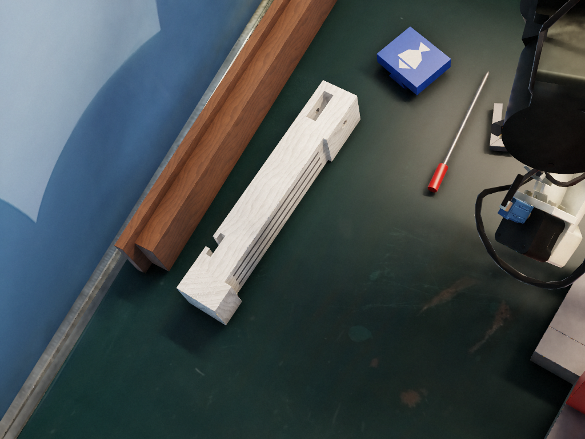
<question>Is the blue square block located at (428, 63) nearer than 400 millimetres to the camera or not? Write 1 for yes and 0 for no.</question>
<answer>0</answer>
<question>Is the surface at (204, 18) at less than 1000 millimetres from the camera? Write 1 for yes and 0 for no.</question>
<answer>1</answer>
<question>Checking: how far is the pilaster located at (300, 147) from my camera right now in mm?</question>
<answer>705 millimetres</answer>
